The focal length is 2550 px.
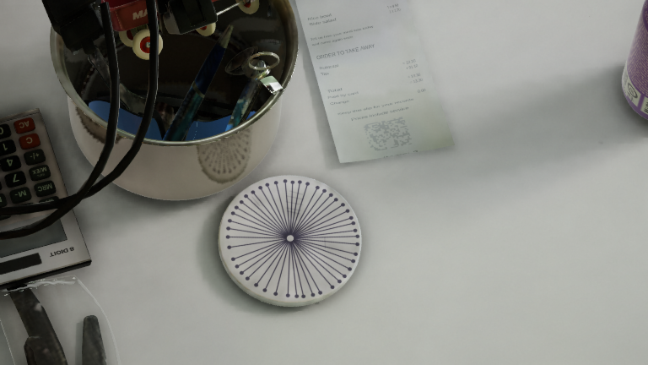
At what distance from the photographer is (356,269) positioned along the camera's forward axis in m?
1.832

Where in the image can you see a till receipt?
(386, 60)

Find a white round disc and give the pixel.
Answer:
(281,231)

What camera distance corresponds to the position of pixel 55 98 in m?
1.888

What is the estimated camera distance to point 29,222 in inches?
71.58

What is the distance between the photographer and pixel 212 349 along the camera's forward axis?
5.895ft

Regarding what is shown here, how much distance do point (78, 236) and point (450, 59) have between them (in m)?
0.321

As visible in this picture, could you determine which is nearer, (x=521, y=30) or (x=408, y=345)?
(x=408, y=345)

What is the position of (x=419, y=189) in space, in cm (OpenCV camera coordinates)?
(7.0, 0.5, 186.6)

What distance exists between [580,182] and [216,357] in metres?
0.303

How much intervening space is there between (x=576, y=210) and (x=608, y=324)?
3.65 inches

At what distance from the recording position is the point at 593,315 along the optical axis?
182.4cm

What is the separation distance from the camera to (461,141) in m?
1.887

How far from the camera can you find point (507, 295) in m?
1.829

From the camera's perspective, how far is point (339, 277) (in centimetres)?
181.9

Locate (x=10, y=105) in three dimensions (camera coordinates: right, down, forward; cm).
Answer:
(-23.1, -5.7, 188.3)

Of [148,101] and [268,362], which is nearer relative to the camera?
[148,101]

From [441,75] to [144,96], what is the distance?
0.224 m

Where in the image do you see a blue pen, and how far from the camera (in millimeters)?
(202, 85), 1825 millimeters

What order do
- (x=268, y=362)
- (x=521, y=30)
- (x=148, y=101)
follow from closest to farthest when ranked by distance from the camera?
1. (x=148, y=101)
2. (x=268, y=362)
3. (x=521, y=30)
